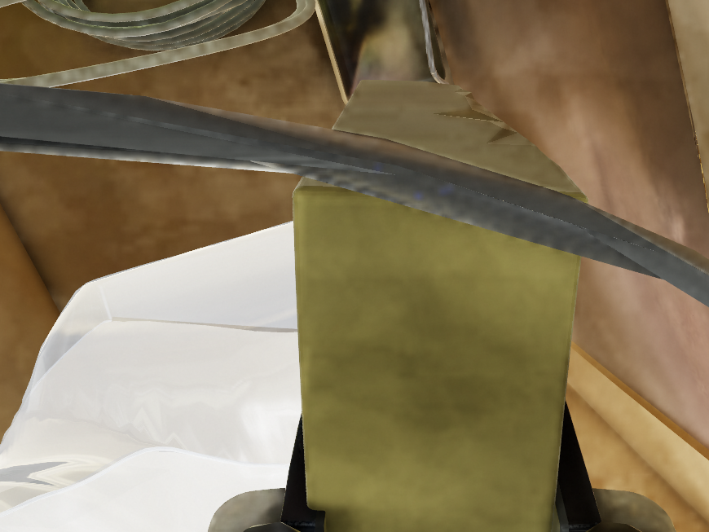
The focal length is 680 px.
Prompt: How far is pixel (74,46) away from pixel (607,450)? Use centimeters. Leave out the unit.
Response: 30.7

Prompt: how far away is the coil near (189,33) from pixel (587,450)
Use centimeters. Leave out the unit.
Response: 24.7

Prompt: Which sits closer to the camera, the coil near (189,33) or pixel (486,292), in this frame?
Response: pixel (486,292)

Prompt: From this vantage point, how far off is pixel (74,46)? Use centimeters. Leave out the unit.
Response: 34.4

